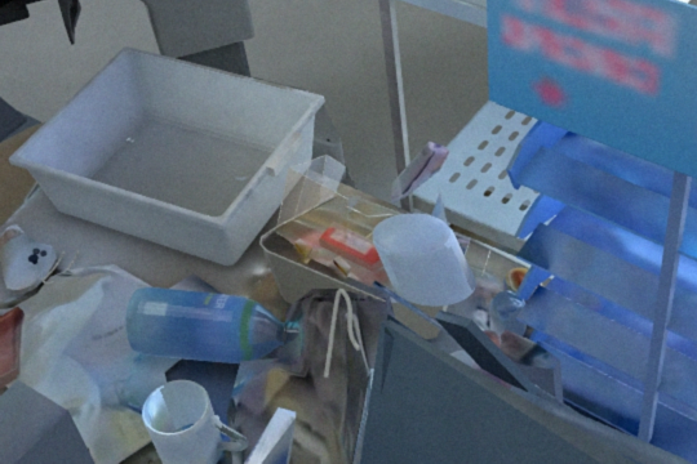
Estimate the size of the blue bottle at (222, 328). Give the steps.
Actual size ≈ 19.6 cm
Edges: (125, 318), (286, 335)
Size in pixels = √((286 − 125)² + (335 − 318)²) = 162 px
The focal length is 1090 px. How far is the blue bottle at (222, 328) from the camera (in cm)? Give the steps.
Depth = focal length × actual size / size in pixels = 1090 × 19.6 / 162 = 131.9 cm
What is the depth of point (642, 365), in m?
1.171
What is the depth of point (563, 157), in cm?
109.1
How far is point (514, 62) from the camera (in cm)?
92.7
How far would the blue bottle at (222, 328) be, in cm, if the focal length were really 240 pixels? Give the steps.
Depth = focal length × actual size / size in pixels = 240 × 19.6 / 162 = 29.0 cm
